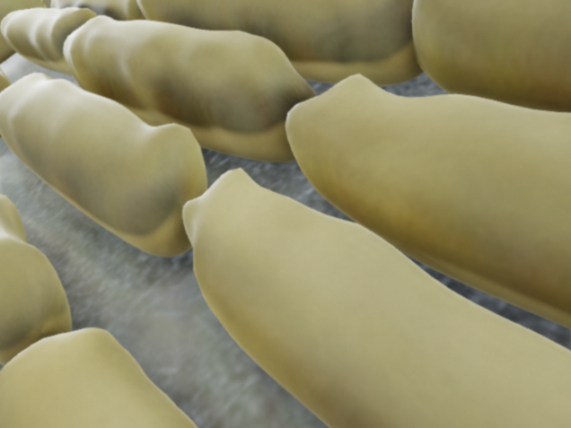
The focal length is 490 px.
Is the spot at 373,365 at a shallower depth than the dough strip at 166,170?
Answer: Yep
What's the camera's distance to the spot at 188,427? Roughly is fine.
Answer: About 8 centimeters
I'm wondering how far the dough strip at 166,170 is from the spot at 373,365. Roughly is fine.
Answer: About 8 centimeters
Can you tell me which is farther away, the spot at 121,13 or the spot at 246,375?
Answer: The spot at 121,13
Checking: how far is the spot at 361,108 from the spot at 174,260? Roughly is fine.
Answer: About 7 centimeters
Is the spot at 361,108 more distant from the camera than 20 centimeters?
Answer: Nope
